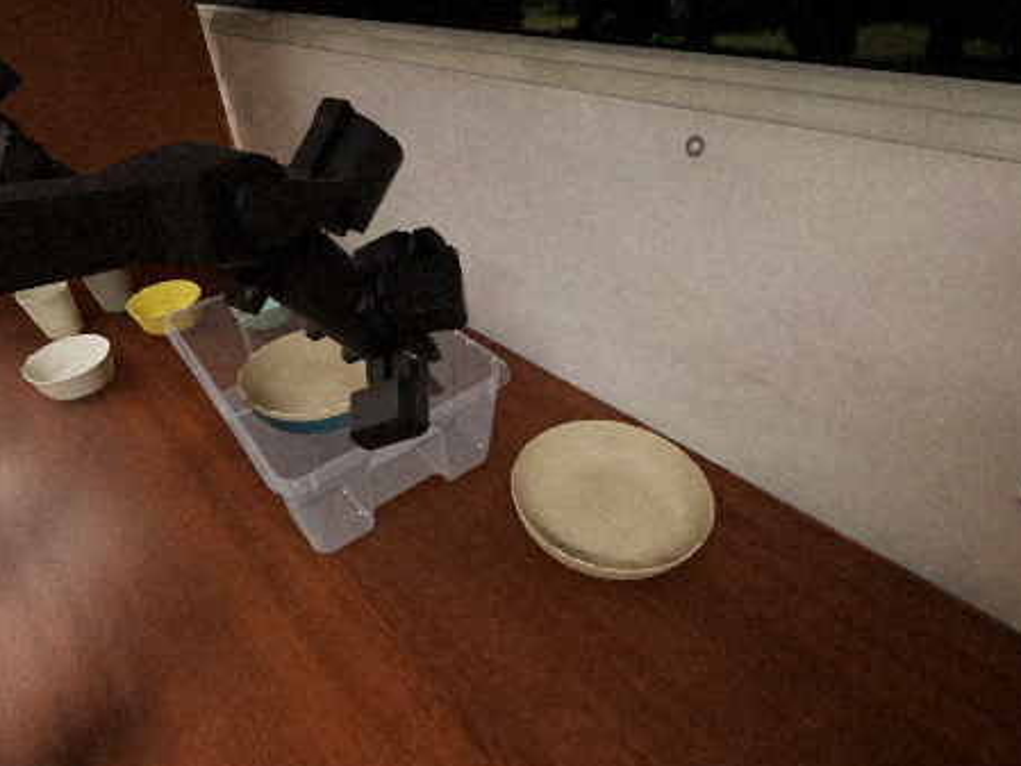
would the large beige bowl at column 599, row 517 be more than 50 centimeters across
Write 1 for yes and 0 for no.
0
